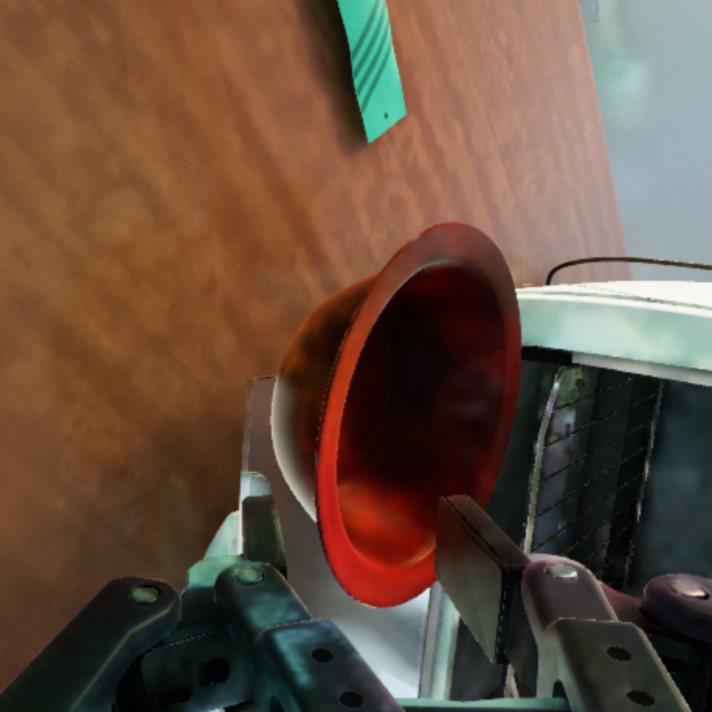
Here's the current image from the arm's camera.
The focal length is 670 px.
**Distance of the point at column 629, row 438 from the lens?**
It's about 56.2cm away.

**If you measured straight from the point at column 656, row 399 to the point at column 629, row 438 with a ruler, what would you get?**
About 3.6cm apart.

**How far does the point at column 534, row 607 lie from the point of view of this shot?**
I'd say 11.7cm.

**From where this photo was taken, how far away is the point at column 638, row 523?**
Depth: 58.3cm.

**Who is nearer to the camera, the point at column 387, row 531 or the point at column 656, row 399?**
Pretty sure it's the point at column 387, row 531.

